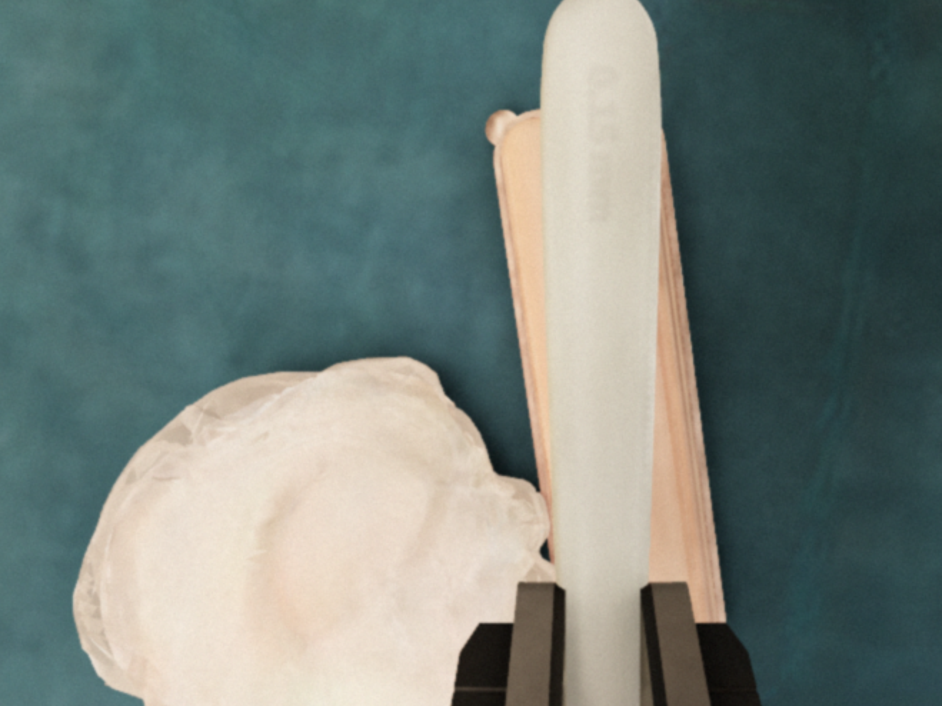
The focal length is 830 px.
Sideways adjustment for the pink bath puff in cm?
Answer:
6.8 cm to the left.
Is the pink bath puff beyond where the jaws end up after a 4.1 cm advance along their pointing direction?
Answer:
Yes.
